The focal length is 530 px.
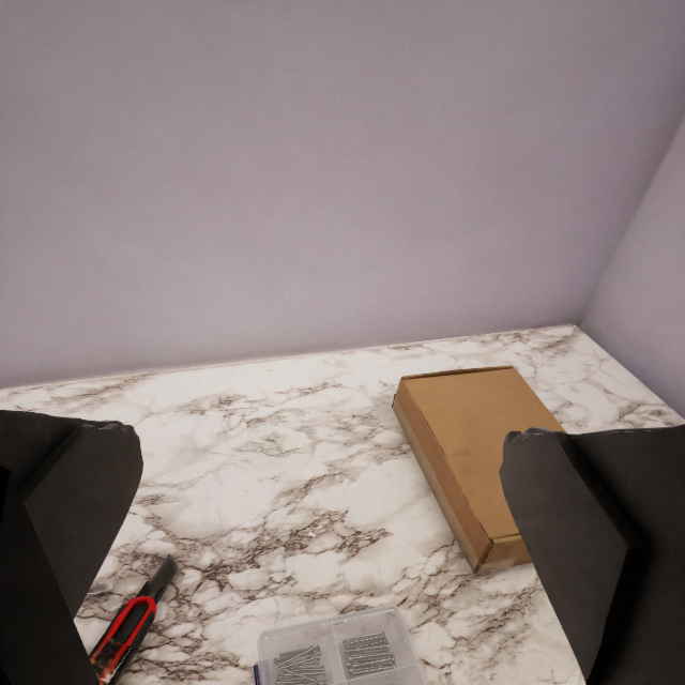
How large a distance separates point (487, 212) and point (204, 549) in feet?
2.013

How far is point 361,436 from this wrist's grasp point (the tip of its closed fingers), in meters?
0.611

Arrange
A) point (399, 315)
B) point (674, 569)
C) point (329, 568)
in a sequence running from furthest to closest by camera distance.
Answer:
point (399, 315), point (329, 568), point (674, 569)

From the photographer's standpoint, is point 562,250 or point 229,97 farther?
point 562,250

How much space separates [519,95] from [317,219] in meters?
0.319

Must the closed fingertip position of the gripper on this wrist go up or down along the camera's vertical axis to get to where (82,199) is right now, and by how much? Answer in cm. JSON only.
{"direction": "up", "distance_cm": 18.1}

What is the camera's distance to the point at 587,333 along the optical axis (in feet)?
3.478

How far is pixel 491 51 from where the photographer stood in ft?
2.155

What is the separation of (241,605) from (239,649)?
1.58 inches

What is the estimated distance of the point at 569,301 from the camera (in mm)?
1012

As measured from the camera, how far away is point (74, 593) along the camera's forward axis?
9.1 cm

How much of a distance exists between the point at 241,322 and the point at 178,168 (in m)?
0.240

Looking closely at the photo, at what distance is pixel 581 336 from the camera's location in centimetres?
100.2

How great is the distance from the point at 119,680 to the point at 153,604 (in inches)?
2.45

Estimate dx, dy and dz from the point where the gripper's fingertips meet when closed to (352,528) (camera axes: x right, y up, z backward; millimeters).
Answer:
(16, -192, -485)

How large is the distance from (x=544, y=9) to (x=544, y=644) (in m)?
0.722

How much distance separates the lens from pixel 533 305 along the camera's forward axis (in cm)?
98.3

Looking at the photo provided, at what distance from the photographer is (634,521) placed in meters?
0.073

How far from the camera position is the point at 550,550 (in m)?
0.094

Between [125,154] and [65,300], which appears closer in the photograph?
[125,154]

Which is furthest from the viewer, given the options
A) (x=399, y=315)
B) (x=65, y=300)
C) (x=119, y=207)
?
(x=399, y=315)

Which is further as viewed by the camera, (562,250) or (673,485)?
(562,250)

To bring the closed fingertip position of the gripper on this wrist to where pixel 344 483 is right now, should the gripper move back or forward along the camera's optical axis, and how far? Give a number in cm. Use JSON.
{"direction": "forward", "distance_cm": 53.3}

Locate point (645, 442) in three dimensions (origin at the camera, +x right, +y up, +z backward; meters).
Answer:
(0.040, -0.013, -0.069)

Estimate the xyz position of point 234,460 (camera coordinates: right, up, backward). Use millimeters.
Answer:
(-133, -146, -650)

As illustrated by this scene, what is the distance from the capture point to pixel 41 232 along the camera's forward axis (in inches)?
23.79

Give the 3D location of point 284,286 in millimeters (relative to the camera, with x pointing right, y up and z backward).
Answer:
(-85, 81, -762)
